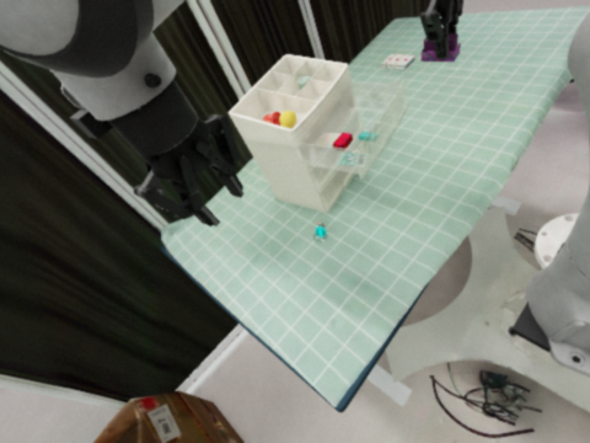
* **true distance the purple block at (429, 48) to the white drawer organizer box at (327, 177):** 311 millimeters.
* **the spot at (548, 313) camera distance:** 399 millimeters.
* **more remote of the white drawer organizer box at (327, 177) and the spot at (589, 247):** The white drawer organizer box at (327, 177).
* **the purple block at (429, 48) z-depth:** 589 millimeters.
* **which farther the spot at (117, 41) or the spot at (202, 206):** The spot at (202, 206).
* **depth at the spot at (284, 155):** 609 millimeters.
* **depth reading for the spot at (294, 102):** 605 millimeters.
